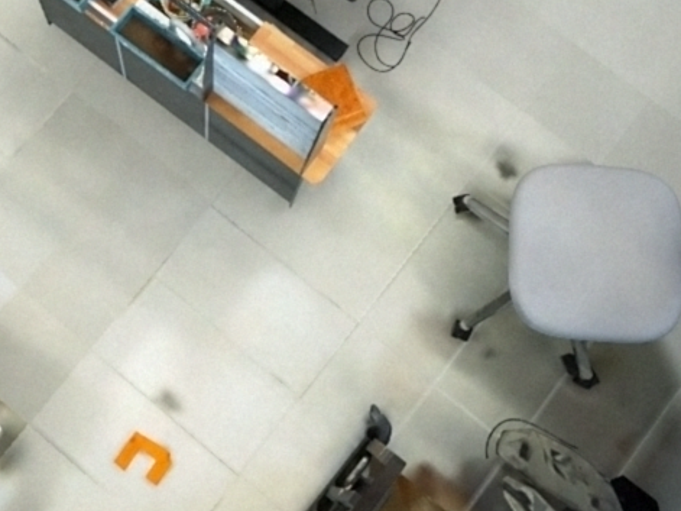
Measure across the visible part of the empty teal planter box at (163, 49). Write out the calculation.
Real size ≈ 26.6 cm
Endpoints: (120, 17), (199, 76)
Size in the image = √((199 − 120)² + (76 − 17)²) = 99 px
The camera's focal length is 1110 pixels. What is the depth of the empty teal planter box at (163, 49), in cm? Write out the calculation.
Depth = focal length × real size ÷ size in the image = 1110 × 26.6 ÷ 99 = 298.2 cm
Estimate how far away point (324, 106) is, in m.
2.60
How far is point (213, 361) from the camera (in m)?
3.49
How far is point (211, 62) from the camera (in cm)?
282.1
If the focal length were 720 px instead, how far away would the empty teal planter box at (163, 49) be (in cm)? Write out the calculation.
Depth = focal length × real size ÷ size in the image = 720 × 26.6 ÷ 99 = 193.5 cm
